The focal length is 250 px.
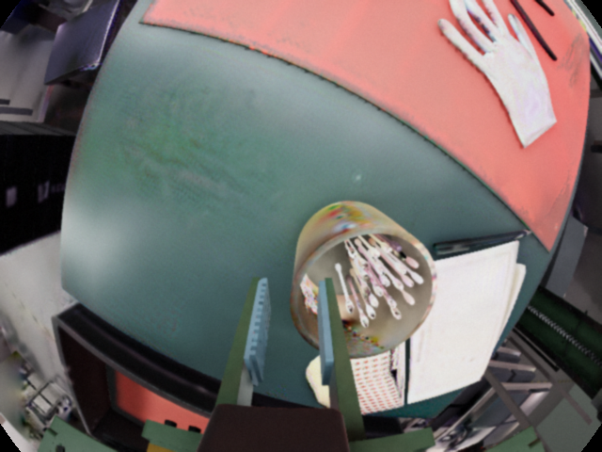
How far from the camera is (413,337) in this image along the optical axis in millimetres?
210

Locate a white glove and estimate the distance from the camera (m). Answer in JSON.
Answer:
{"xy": [524, 94], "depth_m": 0.149}

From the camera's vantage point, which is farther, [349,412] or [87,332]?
[87,332]

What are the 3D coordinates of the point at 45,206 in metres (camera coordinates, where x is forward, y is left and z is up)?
(0.660, 1.102, 0.083)

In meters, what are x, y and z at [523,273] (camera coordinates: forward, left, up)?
(0.203, -0.259, -0.055)

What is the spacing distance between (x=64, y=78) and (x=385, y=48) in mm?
846

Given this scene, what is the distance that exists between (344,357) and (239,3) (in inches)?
9.89

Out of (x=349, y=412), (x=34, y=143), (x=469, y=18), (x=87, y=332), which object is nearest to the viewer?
(x=349, y=412)

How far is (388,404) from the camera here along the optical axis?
0.242m

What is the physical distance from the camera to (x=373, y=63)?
0.521 ft

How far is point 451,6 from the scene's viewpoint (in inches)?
5.32

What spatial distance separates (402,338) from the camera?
0.426ft

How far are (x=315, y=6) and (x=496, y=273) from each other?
300 mm

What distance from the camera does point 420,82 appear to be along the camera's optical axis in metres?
0.162

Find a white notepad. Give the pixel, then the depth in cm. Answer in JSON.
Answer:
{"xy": [443, 338], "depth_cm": 21.2}

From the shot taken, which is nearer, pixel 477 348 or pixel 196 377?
pixel 477 348

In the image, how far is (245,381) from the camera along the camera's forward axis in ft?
0.255

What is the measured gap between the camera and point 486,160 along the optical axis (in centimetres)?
17.6

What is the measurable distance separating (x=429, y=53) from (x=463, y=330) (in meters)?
0.274

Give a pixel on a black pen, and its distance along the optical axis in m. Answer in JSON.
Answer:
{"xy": [437, 247], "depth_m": 0.188}
